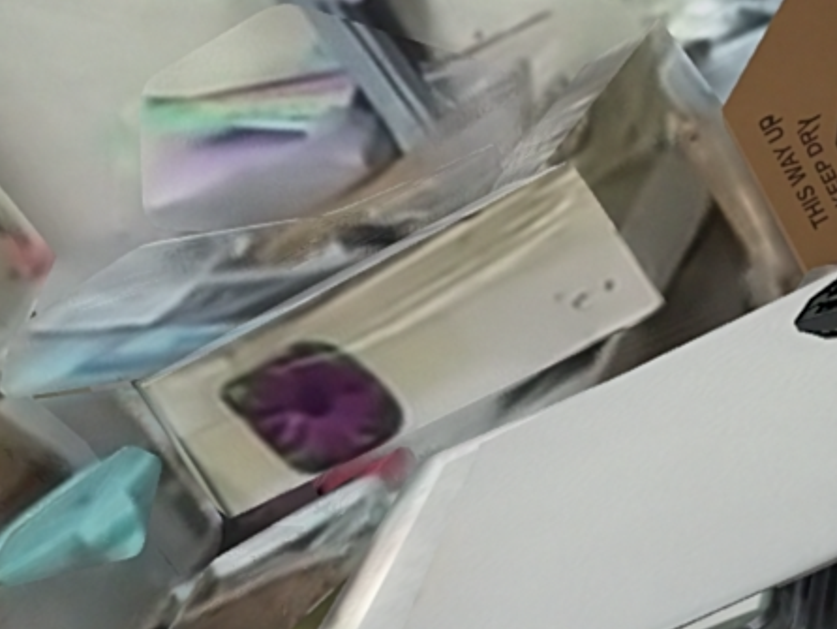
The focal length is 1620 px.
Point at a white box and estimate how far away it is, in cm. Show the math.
Pixel: (263, 408)
Edge pixels: (174, 444), (619, 231)
Span in pixels = √((619 − 174)² + (444 − 231)²) = 493 px
Real span ≈ 24.4 cm
Distance from the camera = focal length × real span / span in pixels = 1620 × 24.4 / 493 = 80.2 cm
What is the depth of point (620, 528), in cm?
50.7
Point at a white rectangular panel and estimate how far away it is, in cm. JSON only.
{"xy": [524, 537], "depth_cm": 53.9}
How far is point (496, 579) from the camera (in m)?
0.522
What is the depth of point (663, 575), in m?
0.464
